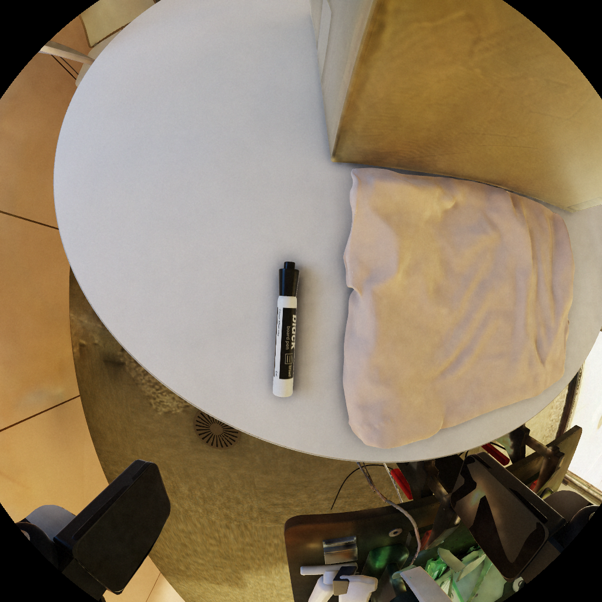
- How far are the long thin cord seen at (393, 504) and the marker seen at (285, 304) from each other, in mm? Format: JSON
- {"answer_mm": 276}
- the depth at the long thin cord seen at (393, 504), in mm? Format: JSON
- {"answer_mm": 219}
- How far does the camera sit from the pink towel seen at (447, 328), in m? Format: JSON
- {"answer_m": 0.232}
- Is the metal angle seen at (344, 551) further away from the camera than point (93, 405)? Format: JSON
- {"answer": false}
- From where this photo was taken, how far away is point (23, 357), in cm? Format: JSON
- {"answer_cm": 59.0}
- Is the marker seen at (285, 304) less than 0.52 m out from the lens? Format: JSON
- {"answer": true}
